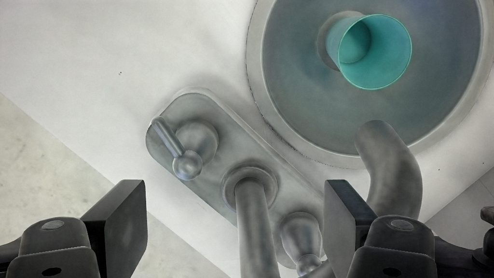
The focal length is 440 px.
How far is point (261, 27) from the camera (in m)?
0.279
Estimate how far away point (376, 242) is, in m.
0.079
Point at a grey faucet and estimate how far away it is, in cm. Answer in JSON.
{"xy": [393, 158], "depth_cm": 17.5}
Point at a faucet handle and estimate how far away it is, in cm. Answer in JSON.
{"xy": [195, 154], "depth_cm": 24.6}
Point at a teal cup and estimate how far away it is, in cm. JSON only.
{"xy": [352, 40], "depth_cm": 34.5}
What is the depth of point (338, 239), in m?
0.114
